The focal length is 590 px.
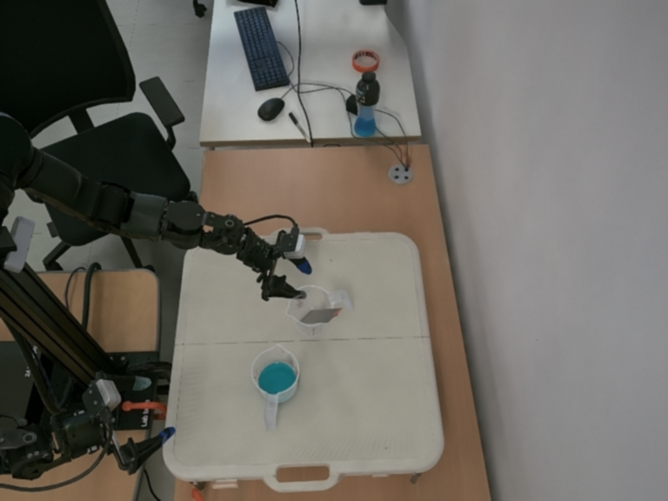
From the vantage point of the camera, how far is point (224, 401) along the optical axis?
119.2 centimetres

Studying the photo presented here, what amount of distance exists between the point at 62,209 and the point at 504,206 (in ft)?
2.780

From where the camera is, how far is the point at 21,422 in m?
0.864

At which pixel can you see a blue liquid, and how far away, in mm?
[275,387], 1182 mm

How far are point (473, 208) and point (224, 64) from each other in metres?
1.048

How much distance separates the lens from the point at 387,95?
1.945 metres

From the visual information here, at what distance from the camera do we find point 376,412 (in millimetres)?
1183

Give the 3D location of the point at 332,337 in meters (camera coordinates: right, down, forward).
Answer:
(-0.003, 0.185, 1.267)

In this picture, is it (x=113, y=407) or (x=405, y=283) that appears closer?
(x=113, y=407)

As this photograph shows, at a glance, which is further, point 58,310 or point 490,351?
point 490,351

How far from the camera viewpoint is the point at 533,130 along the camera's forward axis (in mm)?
1050

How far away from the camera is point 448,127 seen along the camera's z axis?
5.585 feet

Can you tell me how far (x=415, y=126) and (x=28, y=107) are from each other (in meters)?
1.350

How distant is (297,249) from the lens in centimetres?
109.0

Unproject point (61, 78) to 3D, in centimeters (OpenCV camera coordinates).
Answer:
(-96.3, -60.7, 208.9)

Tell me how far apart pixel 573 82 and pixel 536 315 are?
16.21 inches

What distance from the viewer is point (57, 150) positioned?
2214mm

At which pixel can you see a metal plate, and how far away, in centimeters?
(327, 312), 120.0 centimeters

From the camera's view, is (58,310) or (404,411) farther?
(404,411)
